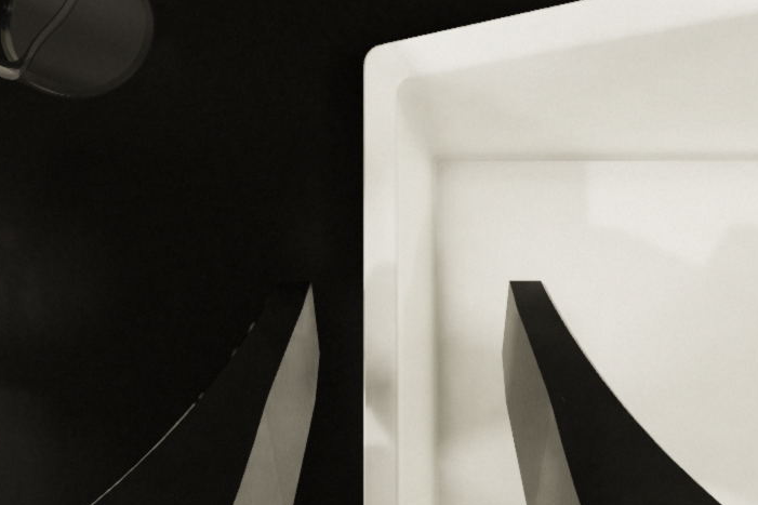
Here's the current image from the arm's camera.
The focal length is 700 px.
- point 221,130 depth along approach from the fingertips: 9.0 centimeters
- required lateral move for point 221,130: Left
